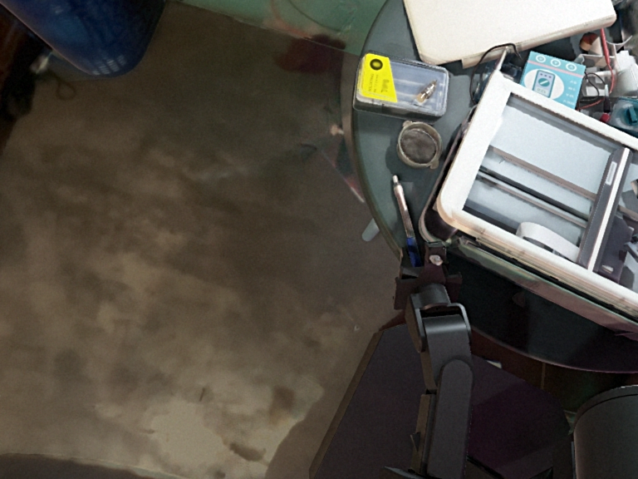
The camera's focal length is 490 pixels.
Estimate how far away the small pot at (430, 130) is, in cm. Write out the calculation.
True span ≈ 8.4 cm
Opposite edges: (417, 169), (422, 122)
Span in the image = √((422 − 417)² + (169 − 122)²) = 47 px
Depth = focal length × true span ÷ span in the image = 490 × 8.4 ÷ 47 = 87.6 cm
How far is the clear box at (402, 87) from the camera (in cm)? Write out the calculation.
True span ≈ 17.1 cm
Opposite edges: (355, 78), (448, 96)
Span in the image = √((448 − 355)² + (96 − 78)²) = 95 px
Depth = focal length × true span ÷ span in the image = 490 × 17.1 ÷ 95 = 88.2 cm
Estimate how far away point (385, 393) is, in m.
1.440
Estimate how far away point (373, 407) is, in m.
1.431
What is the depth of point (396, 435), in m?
1.417
